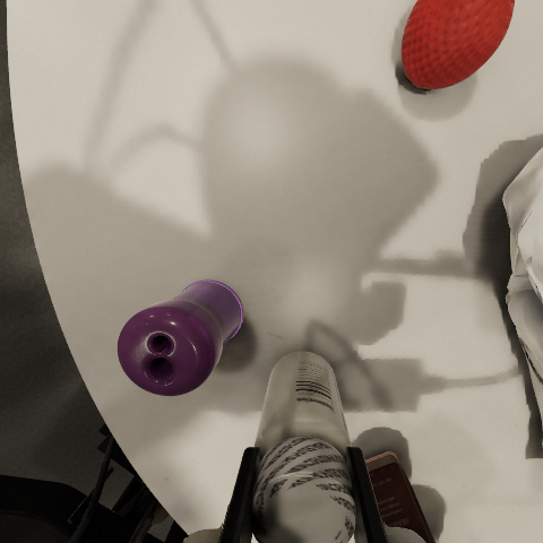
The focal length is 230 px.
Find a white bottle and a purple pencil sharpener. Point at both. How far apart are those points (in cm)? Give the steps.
White bottle: at (303, 381), depth ≈ 12.7 cm
Purple pencil sharpener: at (208, 296), depth ≈ 13.5 cm
Gap across the image ≈ 7.1 cm
Depth gap = 13.5 - 12.7 = 0.8 cm
Straight-line distance = sqrt(gap across the image^2 + depth gap^2) = sqrt(7.1^2 + 0.8^2) = 7.1 cm
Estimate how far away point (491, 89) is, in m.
0.137
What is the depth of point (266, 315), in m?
0.164
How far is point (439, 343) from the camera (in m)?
0.168
